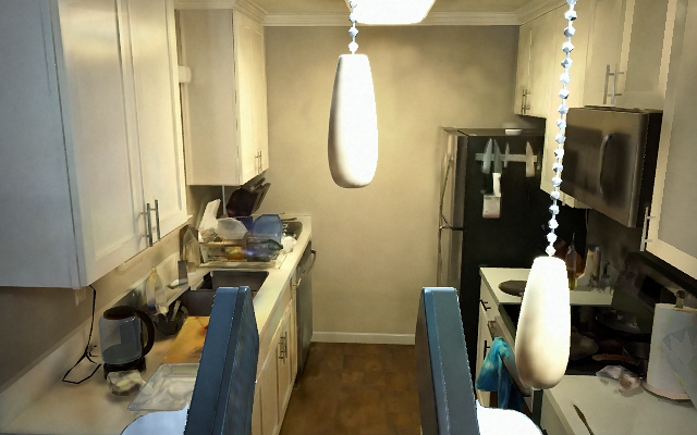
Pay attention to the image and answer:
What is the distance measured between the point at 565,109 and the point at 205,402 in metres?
0.124

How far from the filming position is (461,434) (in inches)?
3.63

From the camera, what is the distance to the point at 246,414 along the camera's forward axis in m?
0.111

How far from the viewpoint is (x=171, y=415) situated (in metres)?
0.097

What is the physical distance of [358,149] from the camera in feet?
0.566

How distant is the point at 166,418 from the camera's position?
97mm

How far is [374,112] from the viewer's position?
0.573 feet

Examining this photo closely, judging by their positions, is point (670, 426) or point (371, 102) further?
point (670, 426)

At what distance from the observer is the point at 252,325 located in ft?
0.391

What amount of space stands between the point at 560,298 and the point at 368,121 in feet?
0.259

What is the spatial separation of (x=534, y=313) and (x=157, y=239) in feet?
6.460

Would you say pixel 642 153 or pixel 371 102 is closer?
pixel 371 102

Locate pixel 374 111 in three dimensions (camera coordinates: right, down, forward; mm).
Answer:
(8, -33, 175)

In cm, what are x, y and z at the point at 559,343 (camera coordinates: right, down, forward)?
(6.4, 3.8, 16.8)

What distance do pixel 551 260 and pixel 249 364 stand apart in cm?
10.1

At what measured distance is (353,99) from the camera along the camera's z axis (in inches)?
6.70

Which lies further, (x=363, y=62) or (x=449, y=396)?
(x=363, y=62)
